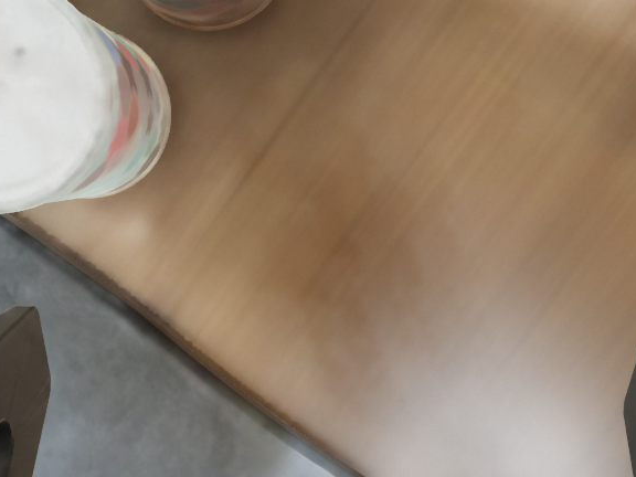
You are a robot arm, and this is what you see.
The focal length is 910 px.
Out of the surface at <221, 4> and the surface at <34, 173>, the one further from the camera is the surface at <221, 4>.
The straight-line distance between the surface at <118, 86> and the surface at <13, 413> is 16.0 centimeters.
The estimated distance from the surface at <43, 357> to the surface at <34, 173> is 12.9 centimeters.
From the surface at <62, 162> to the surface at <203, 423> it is 13.1 centimeters.
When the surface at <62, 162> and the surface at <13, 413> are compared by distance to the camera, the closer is the surface at <13, 413>.
